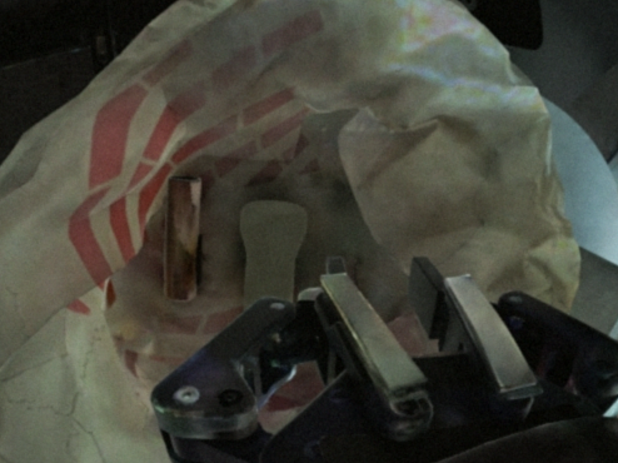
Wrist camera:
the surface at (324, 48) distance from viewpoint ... 14.6 centimetres
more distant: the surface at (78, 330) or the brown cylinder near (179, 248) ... the brown cylinder near (179, 248)
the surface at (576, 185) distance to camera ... 39.9 centimetres
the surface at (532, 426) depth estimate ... 6.5 centimetres
